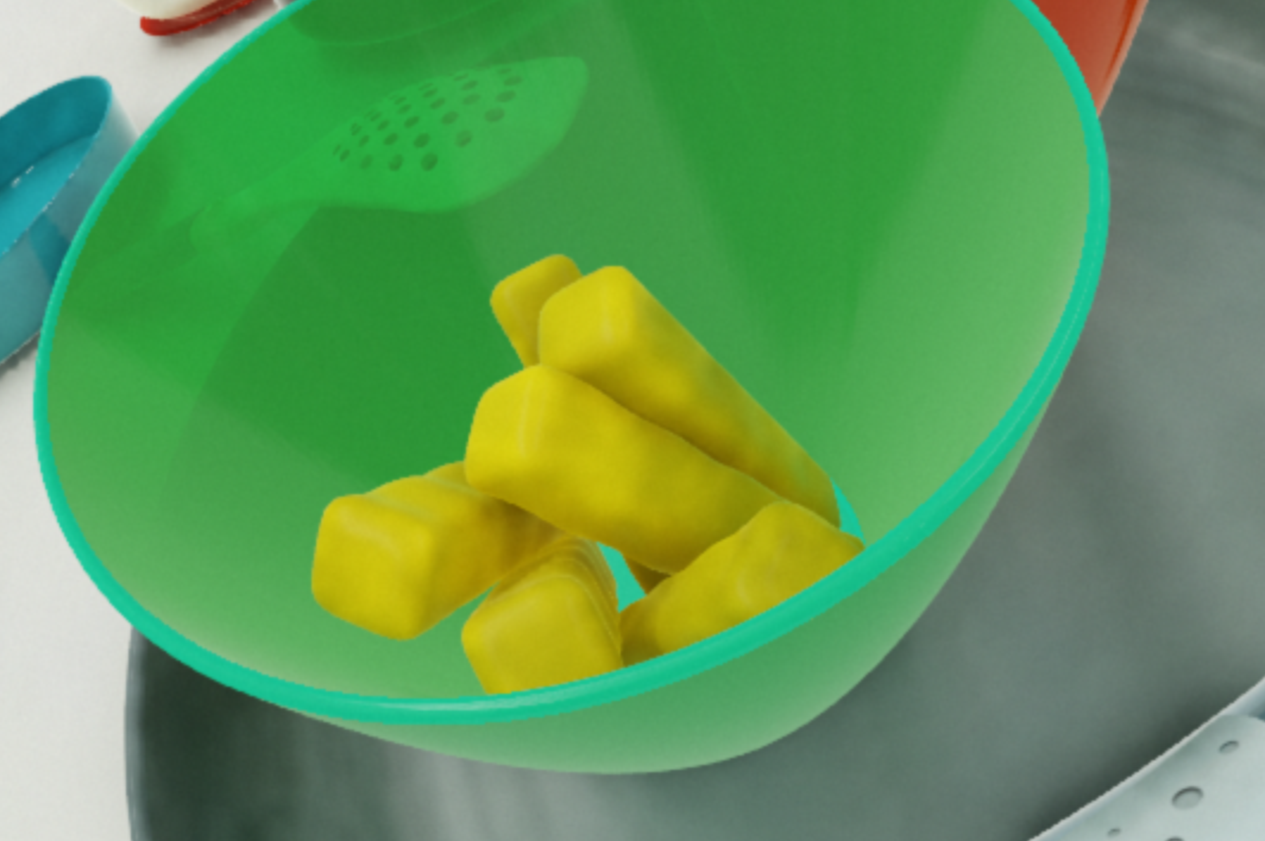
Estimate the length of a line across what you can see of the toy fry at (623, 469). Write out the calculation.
Physical size ≈ 1.3 cm
Edges: (592, 538), (646, 420)
Size in pixels = √((646 - 592)² + (538 - 420)²) = 130 px
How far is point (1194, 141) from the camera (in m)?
0.153
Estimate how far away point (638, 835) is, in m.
0.097
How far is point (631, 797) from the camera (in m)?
0.101
